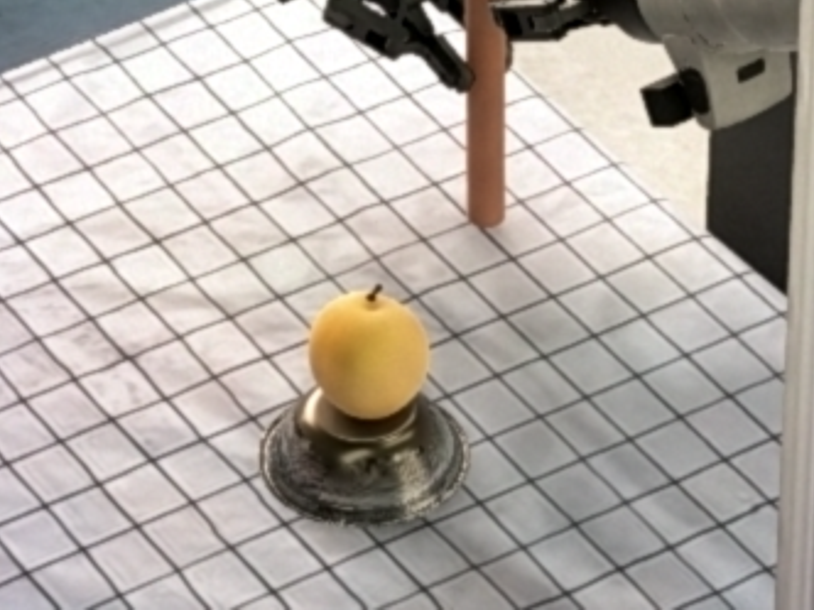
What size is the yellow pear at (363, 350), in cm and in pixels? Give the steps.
Real size ≈ 7.7 cm
Edges: (323, 310), (411, 397)
Size in the image = √((411 - 323)² + (397 - 310)²) = 124 px
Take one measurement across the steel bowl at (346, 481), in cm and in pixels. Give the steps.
Real size ≈ 13.4 cm
Edges: (257, 453), (470, 463)
Size in the image = √((470 - 257)² + (463 - 453)²) = 213 px
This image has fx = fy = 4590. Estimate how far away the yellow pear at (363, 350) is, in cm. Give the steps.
Distance = focal length · real size / size in the image = 4590 · 7.7 / 124 = 285.0 cm
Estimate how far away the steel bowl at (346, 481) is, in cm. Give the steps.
Distance = focal length · real size / size in the image = 4590 · 13.4 / 213 = 288.8 cm
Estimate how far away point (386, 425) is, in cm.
284.8
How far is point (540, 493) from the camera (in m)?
2.858
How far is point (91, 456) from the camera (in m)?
2.885
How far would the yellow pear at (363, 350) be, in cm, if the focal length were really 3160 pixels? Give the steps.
Distance = focal length · real size / size in the image = 3160 · 7.7 / 124 = 196.2 cm
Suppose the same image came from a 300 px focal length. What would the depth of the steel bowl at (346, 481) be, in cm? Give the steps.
Distance = focal length · real size / size in the image = 300 · 13.4 / 213 = 18.9 cm
